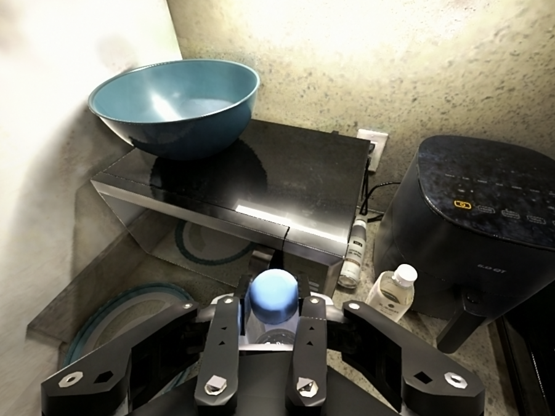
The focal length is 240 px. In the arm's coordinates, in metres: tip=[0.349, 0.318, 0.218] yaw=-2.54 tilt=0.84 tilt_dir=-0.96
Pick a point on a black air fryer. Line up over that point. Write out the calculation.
Black air fryer: at (486, 198)
Where the gripper would land: (280, 359)
Gap right in the image ~ 0.330 m
Gap up in the image ~ 0.197 m
Image right, in the arm's axes = (cos(yaw), sin(yaw)) = (cos(-2.54), sin(-2.54)) = (-0.824, -0.566)
Image up, in the arm's axes = (-sin(yaw), cos(yaw)) = (0.566, -0.824)
Move = gap right * image right + gap up * image up = 0.330 * (-0.824, -0.566) + 0.197 * (0.566, -0.824) = (-0.160, -0.349) m
Target = tip + move = (0.349, 0.318) + (-0.160, -0.349) = (0.189, -0.031) m
Length of the move = sqrt((-0.160)**2 + (-0.349)**2) = 0.384 m
Lined up already (within 0.02 m)? 0.384 >= 0.02, so no
